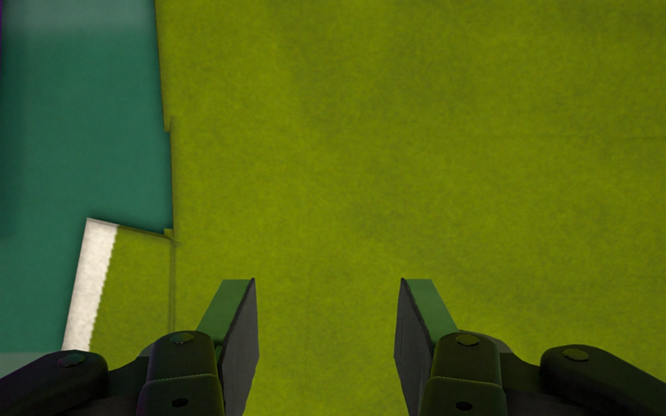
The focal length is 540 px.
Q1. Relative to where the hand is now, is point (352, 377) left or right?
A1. Right

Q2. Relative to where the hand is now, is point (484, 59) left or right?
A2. Right

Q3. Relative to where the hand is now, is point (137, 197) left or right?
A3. Left

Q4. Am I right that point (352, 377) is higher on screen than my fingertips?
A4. No

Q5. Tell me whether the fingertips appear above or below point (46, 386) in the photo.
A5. Above

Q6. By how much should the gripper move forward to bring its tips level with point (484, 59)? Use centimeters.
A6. 12.9 centimeters

